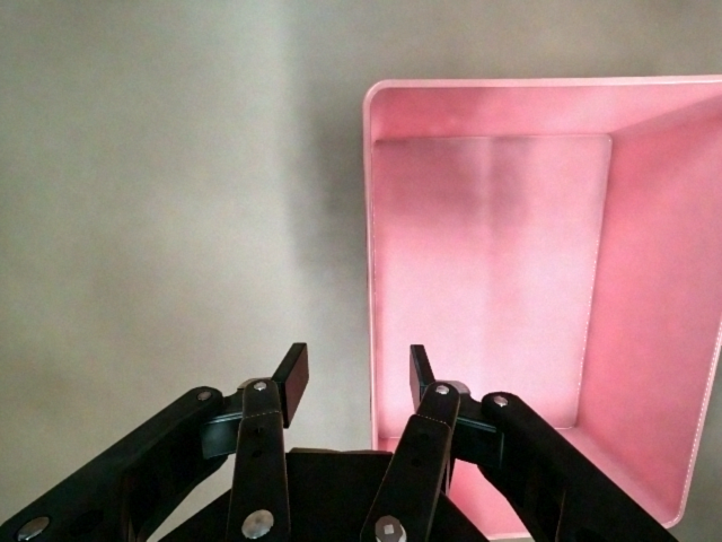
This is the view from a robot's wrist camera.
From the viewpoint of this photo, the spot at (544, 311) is 30.3 centimetres away.
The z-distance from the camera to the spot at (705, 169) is 20.8 centimetres.
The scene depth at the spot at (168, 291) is 28.8 centimetres.
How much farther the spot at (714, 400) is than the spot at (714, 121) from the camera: 13.5 centimetres.
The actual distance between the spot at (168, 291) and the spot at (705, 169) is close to 43.2 centimetres.
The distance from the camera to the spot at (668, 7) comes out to 25.6 centimetres.
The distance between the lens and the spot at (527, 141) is 27.1 centimetres.
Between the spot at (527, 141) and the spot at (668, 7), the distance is 15.3 centimetres.
